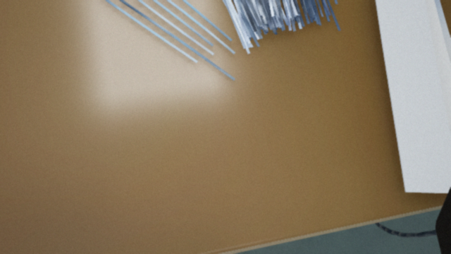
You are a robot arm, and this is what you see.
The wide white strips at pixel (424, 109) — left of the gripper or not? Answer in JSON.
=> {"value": false}
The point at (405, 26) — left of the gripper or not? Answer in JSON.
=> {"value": false}
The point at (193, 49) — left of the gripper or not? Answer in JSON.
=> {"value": true}
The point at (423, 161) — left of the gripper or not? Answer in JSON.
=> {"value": false}
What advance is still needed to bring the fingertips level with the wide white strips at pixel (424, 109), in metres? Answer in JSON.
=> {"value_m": 0.147}
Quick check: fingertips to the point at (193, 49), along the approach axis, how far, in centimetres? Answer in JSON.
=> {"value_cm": 17.0}
